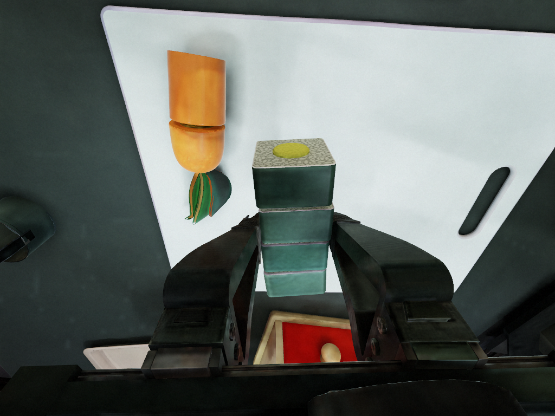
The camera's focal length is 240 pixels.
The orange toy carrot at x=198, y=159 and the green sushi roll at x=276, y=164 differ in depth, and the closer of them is the green sushi roll.
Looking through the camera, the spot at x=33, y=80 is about 182mm away.
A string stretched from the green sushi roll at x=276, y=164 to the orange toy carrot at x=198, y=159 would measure 88mm.
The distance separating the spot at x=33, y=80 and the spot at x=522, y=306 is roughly 607mm.
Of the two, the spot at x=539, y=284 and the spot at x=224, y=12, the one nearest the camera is the spot at x=224, y=12.
